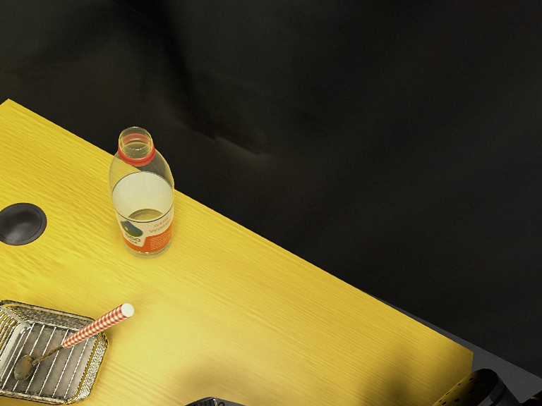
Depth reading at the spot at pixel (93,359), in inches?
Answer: 13.9 inches.
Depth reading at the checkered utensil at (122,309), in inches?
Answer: 12.5 inches.
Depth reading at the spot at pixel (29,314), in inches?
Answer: 14.7 inches.
